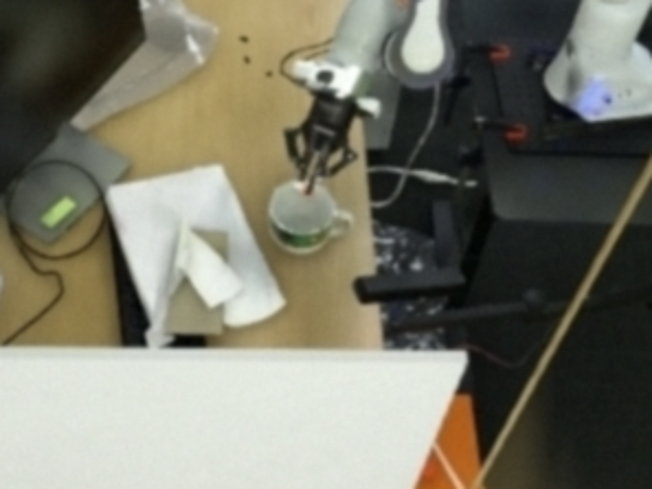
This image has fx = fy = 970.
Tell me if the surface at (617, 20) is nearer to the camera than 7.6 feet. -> Yes
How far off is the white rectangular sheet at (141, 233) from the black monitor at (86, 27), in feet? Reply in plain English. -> It's about 1.2 feet.
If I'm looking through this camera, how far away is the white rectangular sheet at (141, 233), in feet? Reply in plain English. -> About 5.6 feet.
